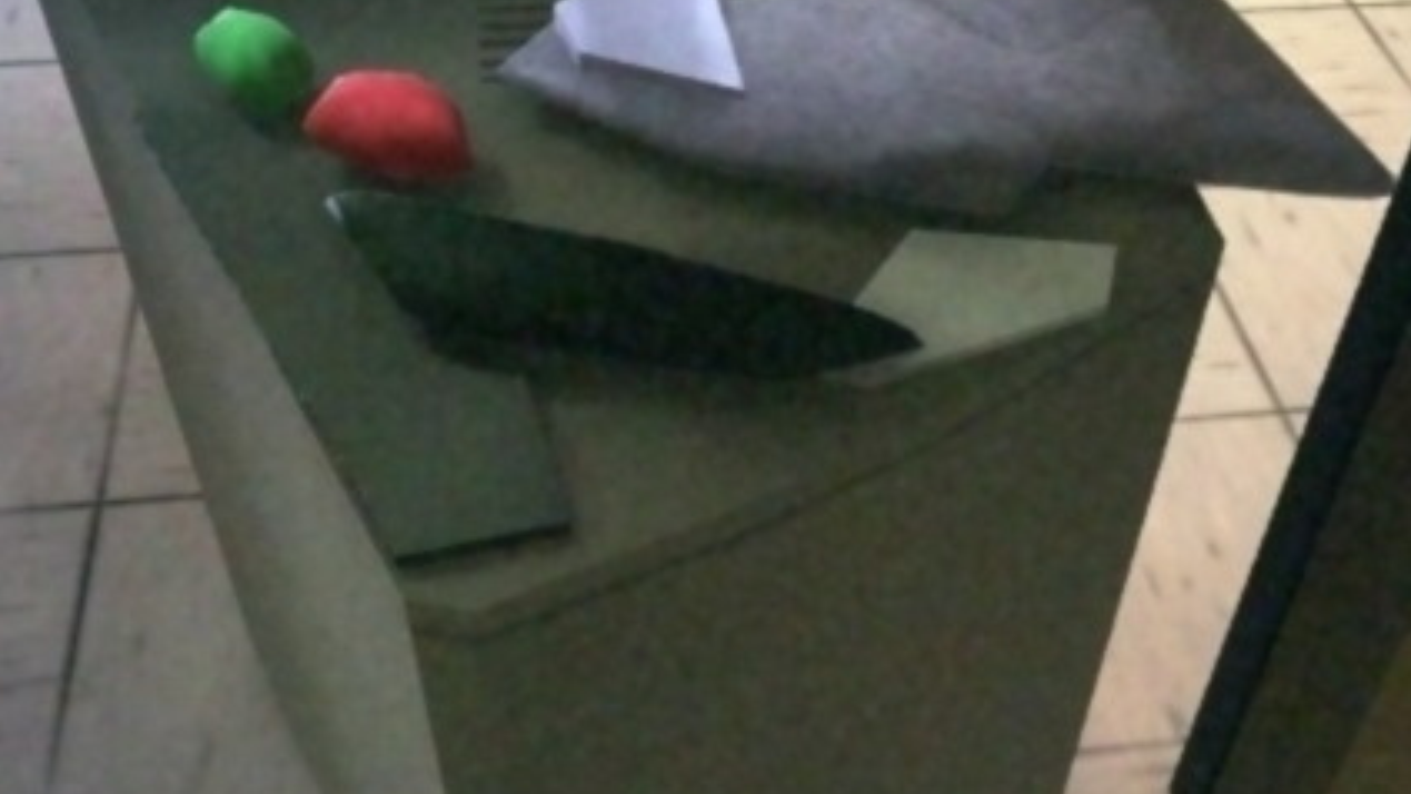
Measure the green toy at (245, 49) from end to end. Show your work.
Actual span ~ 3.7 cm
Edges: (213, 17), (296, 99)
Span in pixels = sqrt((296 - 213)**2 + (99 - 17)**2) = 117 px
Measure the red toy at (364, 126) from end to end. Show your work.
Actual span ~ 5.2 cm
Edges: (303, 126), (462, 126)
Span in pixels = 462 - 303 = 159 px
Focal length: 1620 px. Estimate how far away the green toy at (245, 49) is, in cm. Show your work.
Depth = focal length * actual span / span in pixels = 1620 * 3.7 / 117 = 51.2 cm
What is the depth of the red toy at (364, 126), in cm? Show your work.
Depth = focal length * actual span / span in pixels = 1620 * 5.2 / 159 = 53.0 cm
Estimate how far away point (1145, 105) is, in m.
0.530
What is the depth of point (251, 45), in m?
0.523
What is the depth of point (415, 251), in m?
0.459
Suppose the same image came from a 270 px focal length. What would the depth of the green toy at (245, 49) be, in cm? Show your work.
Depth = focal length * actual span / span in pixels = 270 * 3.7 / 117 = 8.5 cm
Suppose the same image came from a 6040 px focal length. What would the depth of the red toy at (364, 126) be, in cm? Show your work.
Depth = focal length * actual span / span in pixels = 6040 * 5.2 / 159 = 197.5 cm
